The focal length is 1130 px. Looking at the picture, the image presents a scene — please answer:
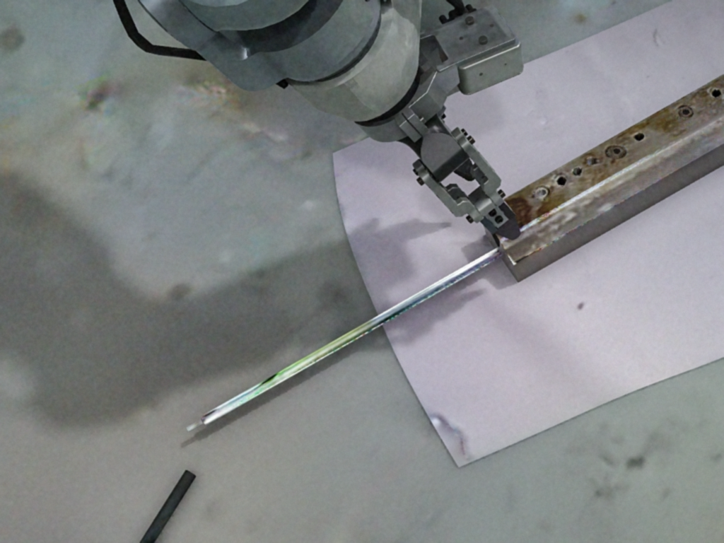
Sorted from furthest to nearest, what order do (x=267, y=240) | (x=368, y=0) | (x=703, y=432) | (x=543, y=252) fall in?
(x=267, y=240) > (x=543, y=252) > (x=703, y=432) > (x=368, y=0)

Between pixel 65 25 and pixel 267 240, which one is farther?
pixel 65 25

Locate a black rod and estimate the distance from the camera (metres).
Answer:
(187, 476), 0.803 metres

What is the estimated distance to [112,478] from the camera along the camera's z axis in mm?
828

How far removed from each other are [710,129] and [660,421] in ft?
0.709

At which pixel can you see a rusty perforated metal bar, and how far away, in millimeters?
[626, 186], 805 millimeters

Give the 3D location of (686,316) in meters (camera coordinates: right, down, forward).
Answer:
(0.224, 0.031, 0.777)

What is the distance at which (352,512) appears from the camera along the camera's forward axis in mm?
770

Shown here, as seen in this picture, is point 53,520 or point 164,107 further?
point 164,107

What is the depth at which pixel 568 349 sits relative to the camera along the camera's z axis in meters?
0.787

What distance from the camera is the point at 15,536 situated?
32.43 inches

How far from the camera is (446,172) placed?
0.685m

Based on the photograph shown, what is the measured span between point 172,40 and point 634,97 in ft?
1.395

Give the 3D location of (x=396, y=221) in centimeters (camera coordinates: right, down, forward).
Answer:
(2.7, -3.9, 87.5)

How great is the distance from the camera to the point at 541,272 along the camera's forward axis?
82.2 cm

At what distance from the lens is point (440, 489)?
76.2 cm

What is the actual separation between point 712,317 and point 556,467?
0.150 m

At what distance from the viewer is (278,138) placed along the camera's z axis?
949mm

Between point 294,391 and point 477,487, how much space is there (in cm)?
15.6
